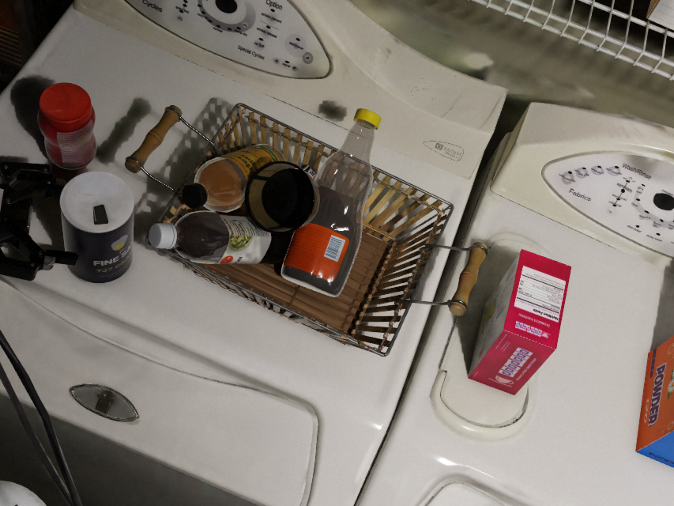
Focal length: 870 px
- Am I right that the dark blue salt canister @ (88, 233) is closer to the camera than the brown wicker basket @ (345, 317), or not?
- yes
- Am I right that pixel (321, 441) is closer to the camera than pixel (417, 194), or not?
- yes
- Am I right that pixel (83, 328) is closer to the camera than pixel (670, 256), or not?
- yes
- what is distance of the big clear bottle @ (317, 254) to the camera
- ~44.0 inches
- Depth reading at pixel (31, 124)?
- ~47.9 inches
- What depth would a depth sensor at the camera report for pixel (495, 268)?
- ~48.8 inches
